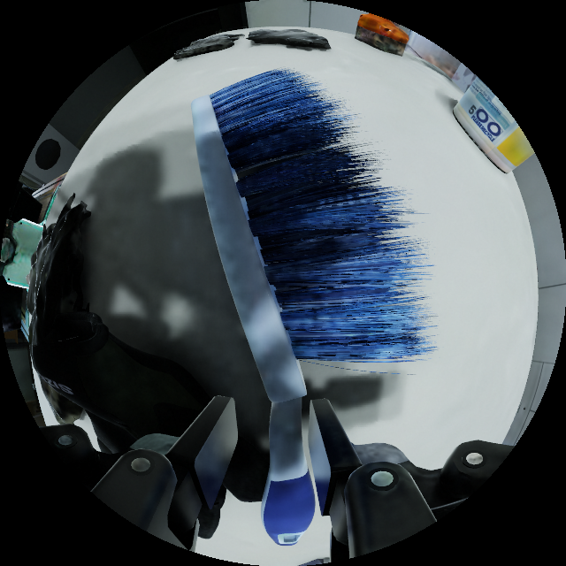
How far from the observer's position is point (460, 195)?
3.56 inches

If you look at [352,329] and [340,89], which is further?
[340,89]

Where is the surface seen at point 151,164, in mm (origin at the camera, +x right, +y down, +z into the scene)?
(-95, -86, 100)

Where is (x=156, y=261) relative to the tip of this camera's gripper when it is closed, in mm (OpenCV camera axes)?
(-64, -62, 30)

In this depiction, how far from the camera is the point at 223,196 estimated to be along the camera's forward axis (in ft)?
0.166

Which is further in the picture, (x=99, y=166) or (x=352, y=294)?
(x=99, y=166)

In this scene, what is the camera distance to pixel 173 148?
0.101 meters

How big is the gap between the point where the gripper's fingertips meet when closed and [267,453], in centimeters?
4.2

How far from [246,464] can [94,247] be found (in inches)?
6.56

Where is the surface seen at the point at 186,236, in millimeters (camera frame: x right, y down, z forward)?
(-50, -24, 91)

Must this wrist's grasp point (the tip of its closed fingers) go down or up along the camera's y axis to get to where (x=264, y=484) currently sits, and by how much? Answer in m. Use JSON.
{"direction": "down", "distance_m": 0.045}

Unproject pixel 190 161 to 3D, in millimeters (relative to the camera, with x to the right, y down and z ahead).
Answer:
(-59, -77, 98)

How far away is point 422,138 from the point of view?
98mm

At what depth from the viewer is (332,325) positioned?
51mm

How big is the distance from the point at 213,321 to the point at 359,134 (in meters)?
0.144

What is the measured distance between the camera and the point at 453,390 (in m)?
0.075

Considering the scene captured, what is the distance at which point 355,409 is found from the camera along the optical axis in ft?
0.254

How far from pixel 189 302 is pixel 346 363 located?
0.259 ft

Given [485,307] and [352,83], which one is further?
[352,83]

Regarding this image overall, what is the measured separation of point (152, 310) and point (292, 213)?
8.7 centimetres

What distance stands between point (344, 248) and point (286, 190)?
0.032 metres

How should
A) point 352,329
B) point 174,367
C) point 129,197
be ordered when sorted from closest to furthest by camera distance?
point 352,329
point 174,367
point 129,197

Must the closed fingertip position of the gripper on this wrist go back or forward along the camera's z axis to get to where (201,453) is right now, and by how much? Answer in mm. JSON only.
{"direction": "back", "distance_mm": 31}

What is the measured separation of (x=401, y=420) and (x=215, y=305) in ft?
0.382

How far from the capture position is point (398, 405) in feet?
0.250

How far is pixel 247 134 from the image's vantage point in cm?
5.6

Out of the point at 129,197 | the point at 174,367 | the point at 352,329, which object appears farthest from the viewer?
the point at 129,197
